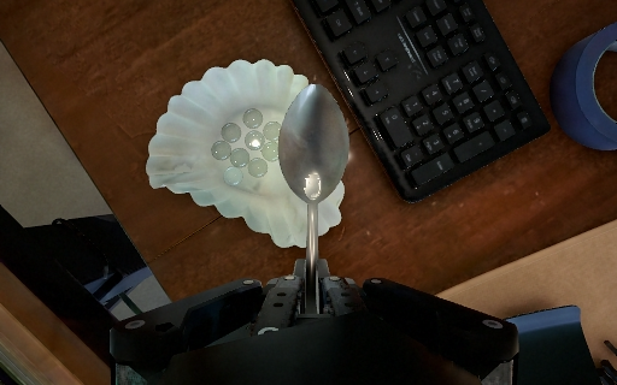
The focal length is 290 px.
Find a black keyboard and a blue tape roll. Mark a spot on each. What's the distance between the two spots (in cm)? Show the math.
Black keyboard: at (442, 108), depth ≈ 25.1 cm
Blue tape roll: at (573, 110), depth ≈ 25.5 cm
Gap in the image plane ≈ 11.5 cm
Depth gap = 25.5 − 25.1 = 0.4 cm
Straight-line distance = √(gap in the image plane² + depth gap²) = √(11.5² + 0.4²) = 11.5 cm
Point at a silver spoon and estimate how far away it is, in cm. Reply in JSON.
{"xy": [317, 141], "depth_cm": 17.9}
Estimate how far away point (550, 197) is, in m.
0.28
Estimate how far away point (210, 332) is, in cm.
11.1
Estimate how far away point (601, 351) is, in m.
0.27
